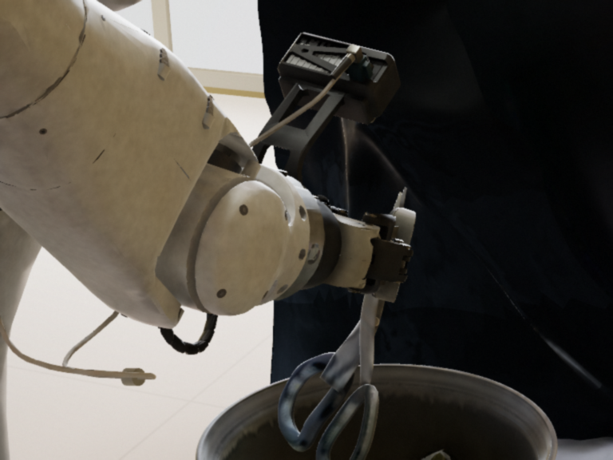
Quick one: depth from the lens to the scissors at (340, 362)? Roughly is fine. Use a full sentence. The range from the camera to the scissors at (340, 362) is 117 centimeters.
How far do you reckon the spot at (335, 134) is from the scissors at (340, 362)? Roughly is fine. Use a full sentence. The scissors at (340, 362) lie at a distance from the spot at (335, 134) of about 31 centimeters.
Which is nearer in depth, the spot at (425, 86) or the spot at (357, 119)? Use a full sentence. Comparing the spot at (425, 86) and the spot at (357, 119), the smaller distance from the camera belongs to the spot at (357, 119).
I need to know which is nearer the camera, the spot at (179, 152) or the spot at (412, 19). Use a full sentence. Between the spot at (179, 152) and the spot at (412, 19), the one more in the foreground is the spot at (179, 152).
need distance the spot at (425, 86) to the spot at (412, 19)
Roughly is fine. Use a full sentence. The actual distance between the spot at (425, 86) and the spot at (412, 19) is close to 7 centimeters.
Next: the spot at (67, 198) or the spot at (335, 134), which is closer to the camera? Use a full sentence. Looking at the spot at (67, 198) and the spot at (335, 134), what sits nearer the lens is the spot at (67, 198).
